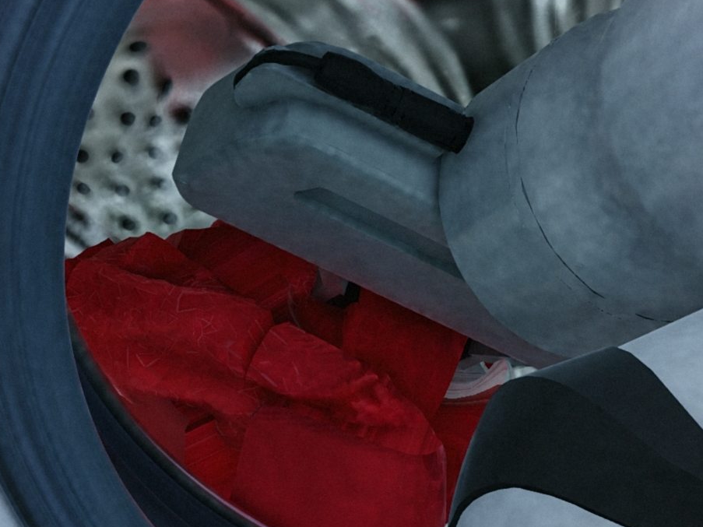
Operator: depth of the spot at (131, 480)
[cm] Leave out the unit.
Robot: 62.0
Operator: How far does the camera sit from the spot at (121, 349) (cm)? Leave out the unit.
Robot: 68.3
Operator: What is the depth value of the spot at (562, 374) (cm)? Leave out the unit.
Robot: 47.6
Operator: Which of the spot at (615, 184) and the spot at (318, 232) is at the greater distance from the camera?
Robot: spot at (318, 232)
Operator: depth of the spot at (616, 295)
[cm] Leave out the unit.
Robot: 56.4
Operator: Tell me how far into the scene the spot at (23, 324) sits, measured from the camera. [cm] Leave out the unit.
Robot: 53.0
